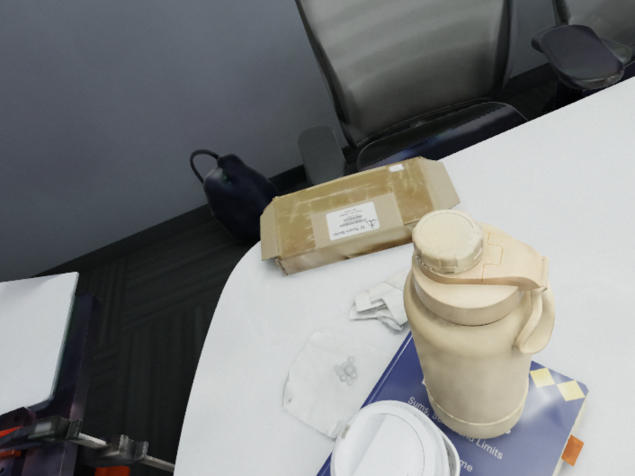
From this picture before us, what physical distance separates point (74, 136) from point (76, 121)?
0.213 feet

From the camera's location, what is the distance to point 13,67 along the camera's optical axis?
4.448ft

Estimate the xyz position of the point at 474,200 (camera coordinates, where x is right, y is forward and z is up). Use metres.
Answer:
(0.249, 0.636, 0.060)

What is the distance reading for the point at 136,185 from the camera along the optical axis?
1766 millimetres

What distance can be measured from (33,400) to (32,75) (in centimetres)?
135.4

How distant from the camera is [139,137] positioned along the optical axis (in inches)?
63.77

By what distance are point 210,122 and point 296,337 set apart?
129.9 cm

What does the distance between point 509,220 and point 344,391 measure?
1.135ft

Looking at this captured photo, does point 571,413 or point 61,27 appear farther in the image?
point 61,27

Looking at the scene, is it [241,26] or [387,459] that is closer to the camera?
[387,459]

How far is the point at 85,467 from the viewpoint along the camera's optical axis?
508 millimetres

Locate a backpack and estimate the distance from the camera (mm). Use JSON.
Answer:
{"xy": [233, 186], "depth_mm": 1487}

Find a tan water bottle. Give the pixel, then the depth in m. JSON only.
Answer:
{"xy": [495, 393], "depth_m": 0.300}

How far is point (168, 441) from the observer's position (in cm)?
132.4

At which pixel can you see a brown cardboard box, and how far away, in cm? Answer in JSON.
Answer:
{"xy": [365, 211], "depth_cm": 61.6}

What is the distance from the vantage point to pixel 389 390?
44.5 centimetres

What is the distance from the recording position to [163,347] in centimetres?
157.9

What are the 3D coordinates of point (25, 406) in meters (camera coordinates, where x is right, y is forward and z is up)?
(-0.326, 0.449, -0.189)

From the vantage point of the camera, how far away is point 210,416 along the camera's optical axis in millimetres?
538

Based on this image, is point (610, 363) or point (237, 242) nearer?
point (610, 363)
